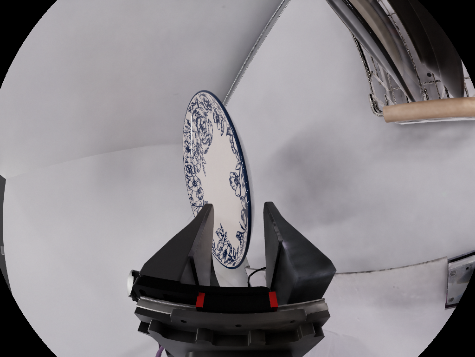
[request] displacement to the white plate at pixel x=216, y=169, fingertip origin, gripper axes
Use centimeters. Use a full sentence.
[reply] In the tool frame, the white plate at pixel x=216, y=169 is offset from the fingertips by 2.6 centimeters to the left, 1.7 centimeters up and 8.1 centimeters forward.
[request] Check the wrist cam and decide if the hand goes up or down to aim at the surface at x=354, y=271. Use a full sentence.
[reply] To face the surface at x=354, y=271 head-on, the arm should shift in its camera frame down.
[request] What horizontal-and-vertical displacement aligns the gripper with the surface at x=347, y=160, in centimeters? Use a full sentence.
[reply] For a straight-on approach to the surface at x=347, y=160, shift the end effector 22.9 centimeters to the right and 0.9 centimeters up.
[request] The surface at x=354, y=271 - right of the hand or not? Reply YES or NO.
[reply] YES.
[request] Are my finger tips less than 20 centimeters off from the surface at x=272, y=155? Reply YES or NO.
[reply] NO.
[request] From the fingertips, how far forward (along the gripper axis) is the surface at x=354, y=271, in centimeters? Use a full sentence.
[reply] In the pointing direction, the distance still to close between the jaws and the surface at x=354, y=271 is 9.9 centimeters.
